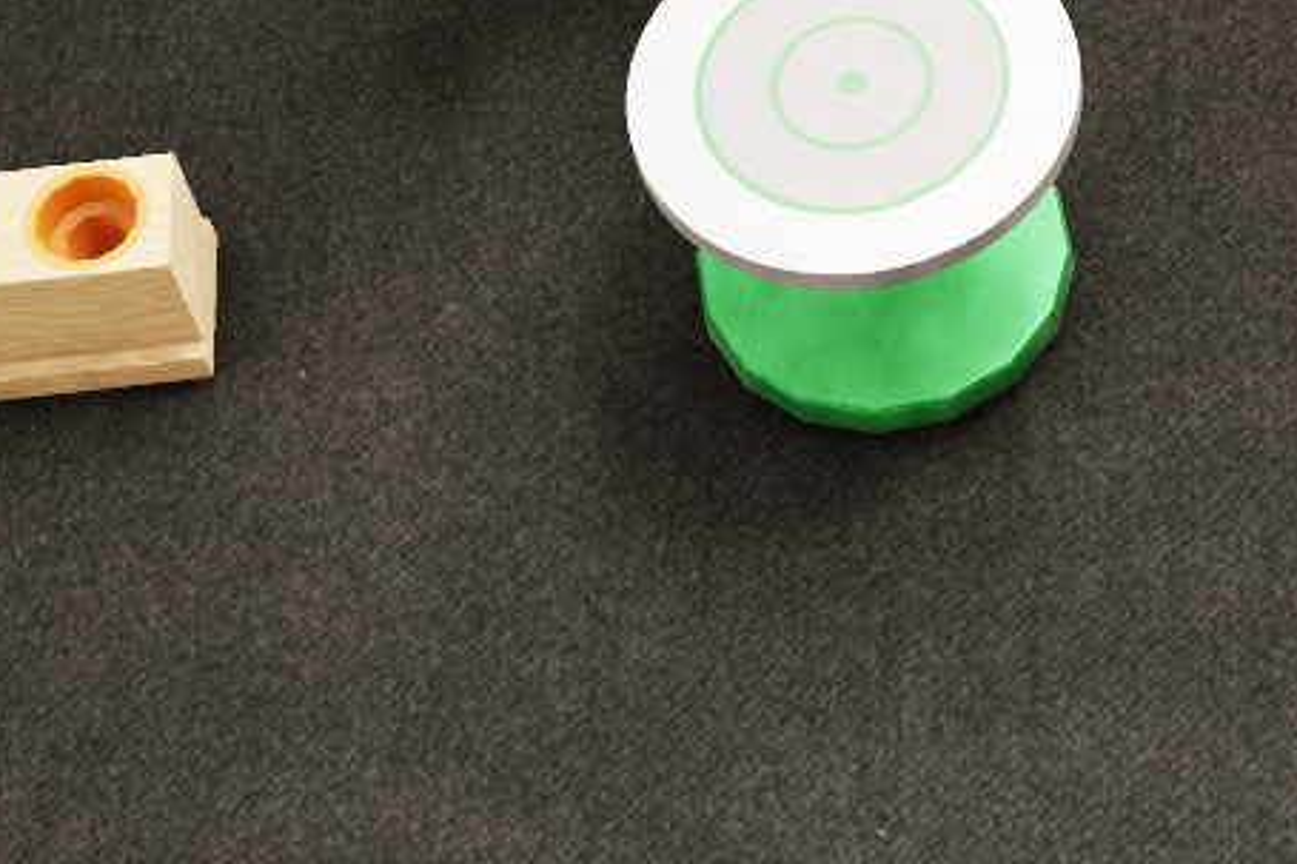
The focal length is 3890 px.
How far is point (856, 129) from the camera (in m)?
1.01
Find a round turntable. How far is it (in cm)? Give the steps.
Position in the image: (876, 252)
Edges: (636, 156), (1056, 176)
Size in pixels = √((1056 − 636)² + (176 − 156)²) = 420 px
Physical size ≈ 11.0 cm
Depth = focal length × physical size / size in pixels = 3890 × 11.0 / 420 = 101.9 cm
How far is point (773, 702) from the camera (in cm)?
102.9
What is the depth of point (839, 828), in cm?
100.7
